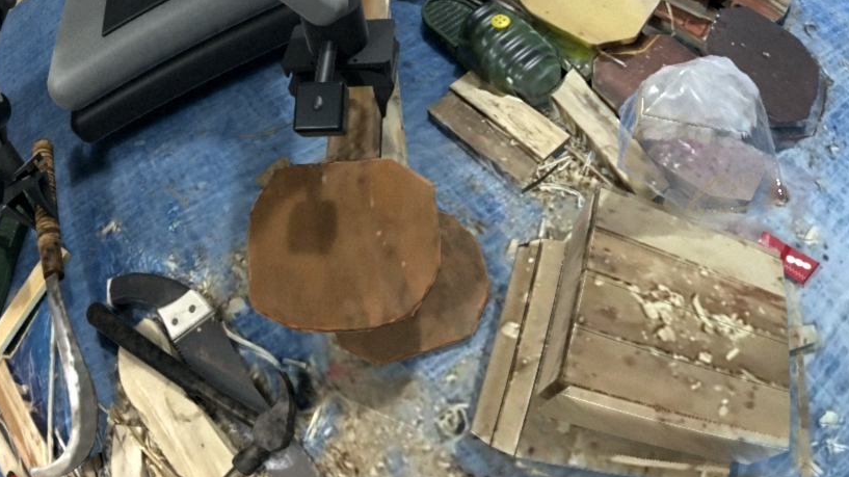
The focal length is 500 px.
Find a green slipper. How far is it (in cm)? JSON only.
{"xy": [457, 27], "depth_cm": 75.7}
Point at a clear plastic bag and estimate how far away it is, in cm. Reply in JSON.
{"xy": [721, 166], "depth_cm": 45.5}
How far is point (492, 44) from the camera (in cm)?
66.8
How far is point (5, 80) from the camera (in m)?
0.962
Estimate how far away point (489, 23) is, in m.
0.675
